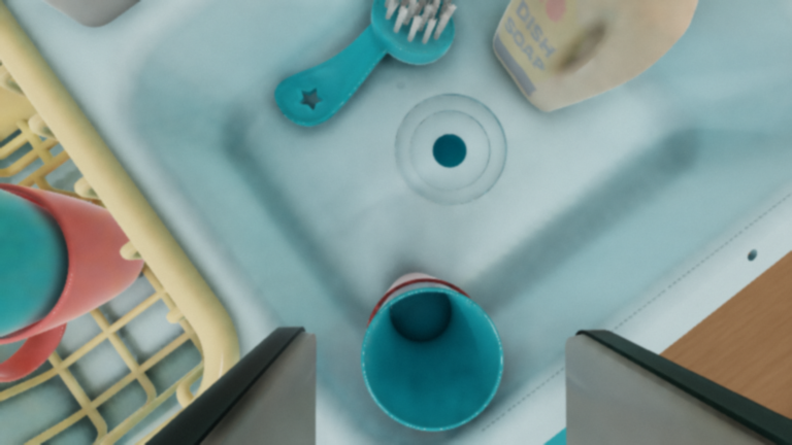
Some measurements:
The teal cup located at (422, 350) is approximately 0.042 m in width.
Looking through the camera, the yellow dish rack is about 0.128 m away.
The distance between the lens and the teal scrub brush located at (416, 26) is 0.132 m.
